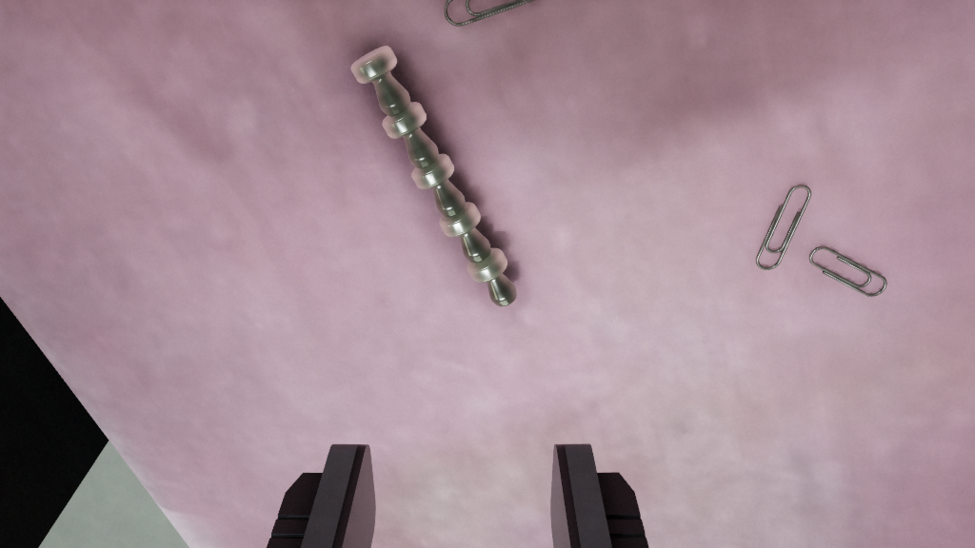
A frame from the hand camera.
Could you work out the full three-part move from my fingertips to the small metal paper clip at (775, 223)? Answer: Right by 8.9 centimeters, then up by 1.4 centimeters, then forward by 9.4 centimeters.
depth of the dark segmented rod at (433, 167) Answer: Roughly 19.9 centimeters.
To aim the TCP right at the dark segmented rod at (433, 167), is that up or down in the image? Answer: Up.
Robot, how far are your fingertips from point (49, 465)? Answer: Roughly 34.2 centimeters.
Distance of point (378, 84) from the lens? Answer: Roughly 18.9 centimeters.
Aligning with point (378, 84). Lateral correction? Vertical correction? Answer: Left by 2.3 centimeters, then up by 5.7 centimeters.
Is point (26, 497) found on the right side of the jaws from the camera's view? Answer: No.
would 30 centimeters of forward travel leave the gripper short of point (26, 497) Answer: No.
